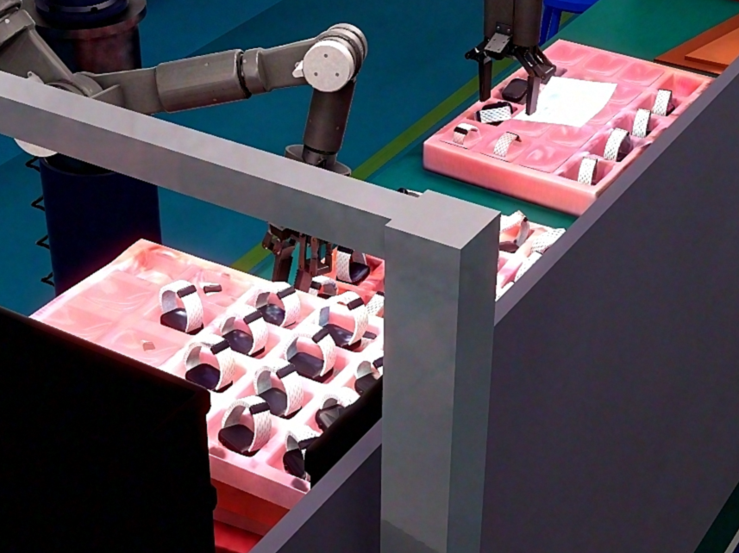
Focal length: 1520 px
> What depth does the camera see the spot at (714,456) at, in metres?
1.6 meters
> what depth is the white paper sheet located at (558,108) at
[metres]
2.5 meters
> I'd like the distance from the camera to the spot at (335,282). [metres]
2.0 meters
> From where the camera stands, is the watch located at (313,369) or the spot at (505,533) closer?
The spot at (505,533)
> am i right that the spot at (163,318) is further from camera than the spot at (428,176)
Answer yes or no.
No
> Checking: how far is the watch located at (313,369) from the white paper sheet located at (558,108), in metres?
1.0 meters
> depth of the spot at (469,180)
[metres]
2.4 meters
